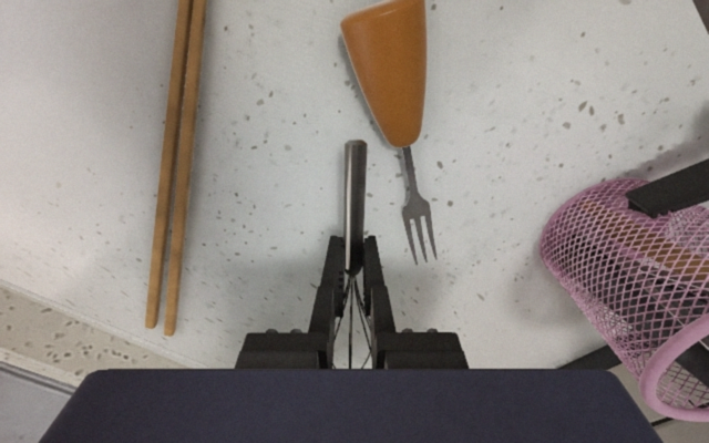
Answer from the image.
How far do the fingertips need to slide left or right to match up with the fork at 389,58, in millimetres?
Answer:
right 15
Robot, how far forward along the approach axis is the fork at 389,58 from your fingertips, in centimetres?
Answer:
1.4
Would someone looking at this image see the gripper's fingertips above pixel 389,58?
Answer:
no
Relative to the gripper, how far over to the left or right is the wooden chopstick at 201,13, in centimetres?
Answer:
left 6.5
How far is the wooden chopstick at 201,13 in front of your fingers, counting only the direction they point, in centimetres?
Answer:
3.7
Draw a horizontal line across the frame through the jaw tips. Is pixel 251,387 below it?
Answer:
yes
